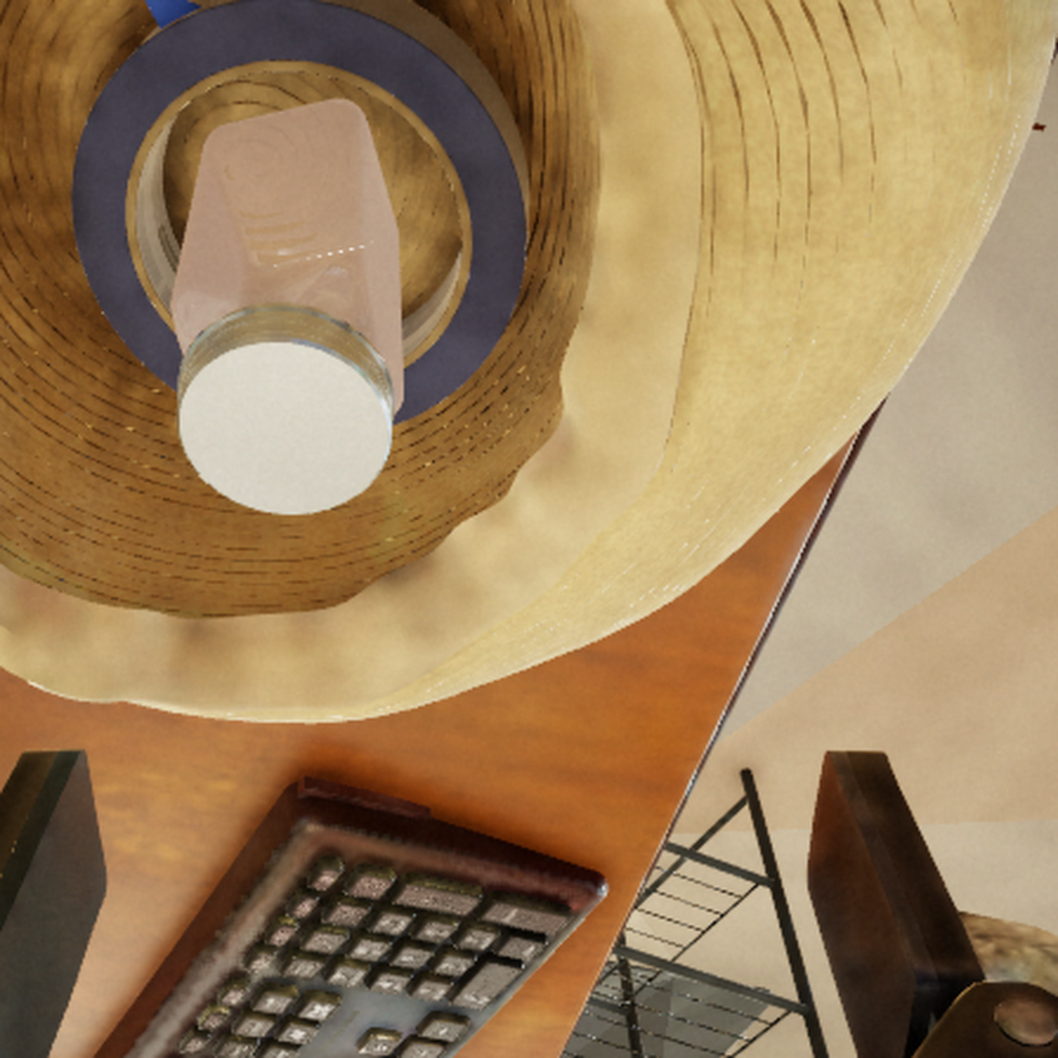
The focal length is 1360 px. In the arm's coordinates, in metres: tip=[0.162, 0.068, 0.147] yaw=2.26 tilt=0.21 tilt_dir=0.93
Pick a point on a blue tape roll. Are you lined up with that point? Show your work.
Blue tape roll: pixel (468, 322)
Going straight down, the gripper lands at: (425, 123)
Error right in the image: about 0.008 m
Error up in the image: about -0.034 m
Image right, in the arm's axes = (cos(yaw), sin(yaw)) = (cos(2.26), sin(2.26)) = (-0.636, 0.772)
Image up, in the arm's axes = (-sin(yaw), cos(yaw)) = (-0.772, -0.636)
Move = error right * image right + error up * image up = 0.008 * (-0.636, 0.772) + (-0.034) * (-0.772, -0.636) = (0.021, 0.028) m
New position = tip + move = (0.162, 0.068) + (0.021, 0.028) = (0.183, 0.096) m
Distance to move = sqrt(0.021^2 + 0.028^2) = 0.035 m
Lined up (within 0.02 m)? 0.035 >= 0.02, so no
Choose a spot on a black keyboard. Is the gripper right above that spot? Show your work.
Black keyboard: pixel (272, 1002)
Going straight down, the gripper lands at: (425, 123)
Error right in the image: about -0.070 m
Error up in the image: about -0.346 m
Image right, in the arm's axes = (cos(yaw), sin(yaw)) = (cos(2.26), sin(2.26)) = (-0.636, 0.772)
Image up, in the arm's axes = (-sin(yaw), cos(yaw)) = (-0.772, -0.636)
Move = error right * image right + error up * image up = -0.070 * (-0.636, 0.772) + (-0.346) * (-0.772, -0.636) = (0.312, 0.166) m
New position = tip + move = (0.162, 0.068) + (0.312, 0.166) = (0.474, 0.234) m
Distance to move = sqrt(0.312^2 + 0.166^2) = 0.353 m
Lined up (within 0.02 m)? 0.353 >= 0.02, so no
